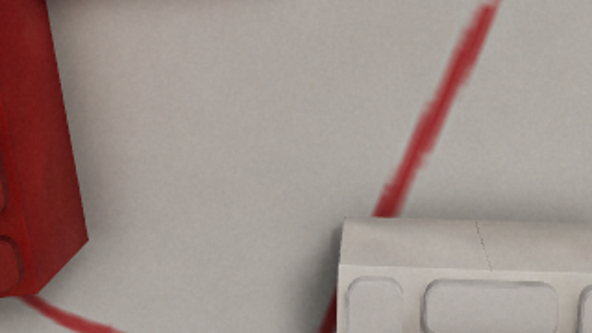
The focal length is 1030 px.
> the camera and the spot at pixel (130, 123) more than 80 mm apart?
Yes
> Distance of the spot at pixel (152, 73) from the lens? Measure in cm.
12.5 cm
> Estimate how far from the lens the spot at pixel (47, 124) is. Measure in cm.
11.9 cm
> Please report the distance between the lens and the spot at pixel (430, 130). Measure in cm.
12.4 cm
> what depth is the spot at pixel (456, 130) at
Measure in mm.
124 mm
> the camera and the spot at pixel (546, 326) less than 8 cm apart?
No
